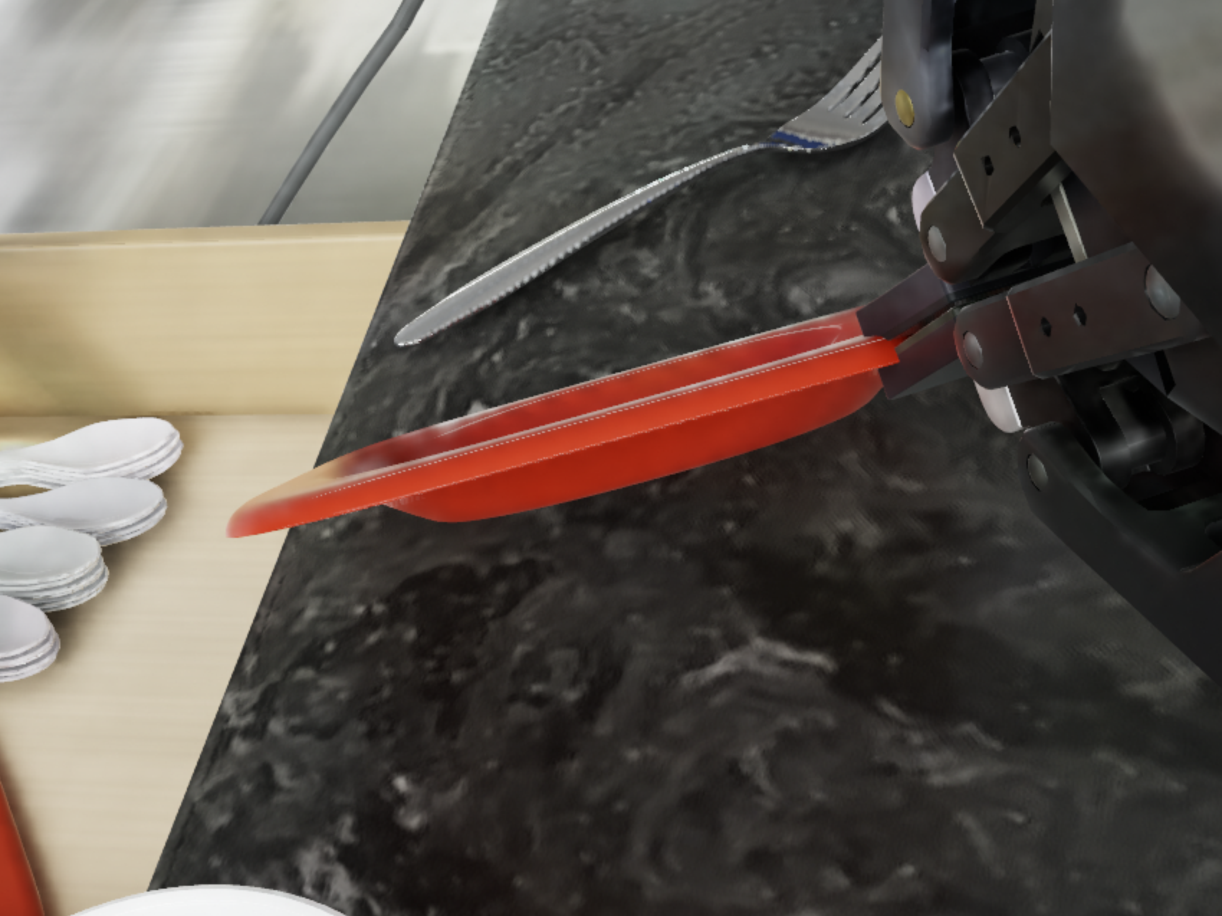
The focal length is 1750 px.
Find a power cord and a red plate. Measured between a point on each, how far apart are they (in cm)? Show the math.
Power cord: pixel (311, 154), depth ≈ 71.8 cm
Red plate: pixel (833, 350), depth ≈ 27.4 cm
Offset in the image plane ≈ 15.7 cm
Depth offset = 71.8 - 27.4 = 44.4 cm
Total distance = √(offset in the image plane² + depth offset²) = √(15.7² + 44.4²) = 47.1 cm
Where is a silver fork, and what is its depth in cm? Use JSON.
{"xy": [807, 133], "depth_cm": 51.5}
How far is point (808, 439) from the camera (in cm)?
40.5
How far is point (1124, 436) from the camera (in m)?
0.23
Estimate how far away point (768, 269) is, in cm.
46.4
